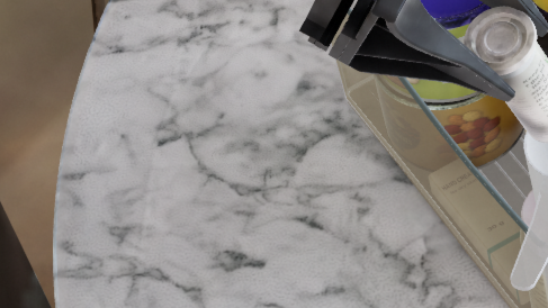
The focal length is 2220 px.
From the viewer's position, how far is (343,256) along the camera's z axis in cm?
127.7

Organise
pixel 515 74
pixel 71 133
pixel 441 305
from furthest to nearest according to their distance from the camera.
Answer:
pixel 71 133, pixel 441 305, pixel 515 74

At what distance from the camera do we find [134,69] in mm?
1396

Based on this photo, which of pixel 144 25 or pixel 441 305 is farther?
pixel 144 25

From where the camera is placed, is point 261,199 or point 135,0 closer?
point 261,199

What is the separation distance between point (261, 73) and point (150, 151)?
86 millimetres

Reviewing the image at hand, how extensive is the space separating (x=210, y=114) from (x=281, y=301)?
0.15 m

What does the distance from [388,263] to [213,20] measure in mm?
228

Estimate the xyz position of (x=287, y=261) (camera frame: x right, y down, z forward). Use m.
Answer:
(0.008, 0.062, 1.283)

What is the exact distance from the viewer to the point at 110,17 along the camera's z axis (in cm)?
142.7

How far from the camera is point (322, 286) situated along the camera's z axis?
1.27 metres

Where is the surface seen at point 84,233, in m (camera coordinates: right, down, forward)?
(-0.113, 0.047, 1.323)

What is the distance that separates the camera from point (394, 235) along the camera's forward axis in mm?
1280

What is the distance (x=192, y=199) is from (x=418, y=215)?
137mm

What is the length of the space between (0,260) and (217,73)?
437 mm

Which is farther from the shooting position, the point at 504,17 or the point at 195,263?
the point at 195,263

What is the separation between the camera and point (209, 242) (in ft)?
4.27

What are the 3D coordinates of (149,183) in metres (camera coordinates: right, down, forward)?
(-0.075, 0.018, 1.337)

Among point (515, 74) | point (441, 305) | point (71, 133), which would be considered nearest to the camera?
point (515, 74)

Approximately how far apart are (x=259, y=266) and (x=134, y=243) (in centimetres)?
8.0

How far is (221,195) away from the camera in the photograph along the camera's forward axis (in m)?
1.32

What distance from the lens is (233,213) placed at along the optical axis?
51.64 inches

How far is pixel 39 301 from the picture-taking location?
6.059 ft
